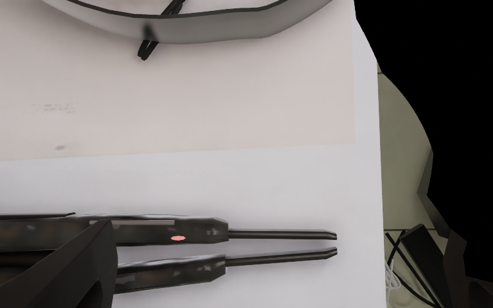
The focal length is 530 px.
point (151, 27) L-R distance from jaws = Left by 5.8 centimetres
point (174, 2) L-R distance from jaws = Left by 5.0 centimetres
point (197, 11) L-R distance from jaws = Left by 3.7 centimetres
